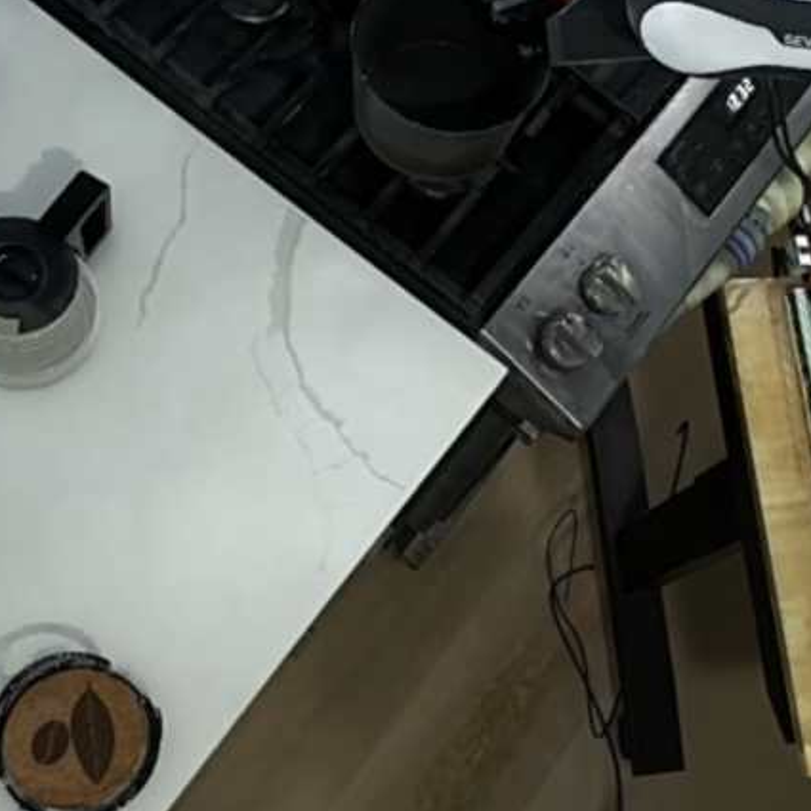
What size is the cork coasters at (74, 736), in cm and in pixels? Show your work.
True size: about 9.8 cm
Edges: (74, 669), (74, 809)
Size in the image = 809 - 669 = 140 px
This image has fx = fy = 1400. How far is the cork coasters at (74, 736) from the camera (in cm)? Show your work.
Distance = focal length * true size / size in the image = 1400 * 9.8 / 140 = 98.0 cm
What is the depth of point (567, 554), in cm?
216.2
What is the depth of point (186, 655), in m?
1.11
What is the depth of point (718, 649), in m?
2.17
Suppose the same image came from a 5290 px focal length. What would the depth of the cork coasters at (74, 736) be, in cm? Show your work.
Distance = focal length * true size / size in the image = 5290 * 9.8 / 140 = 370.3 cm
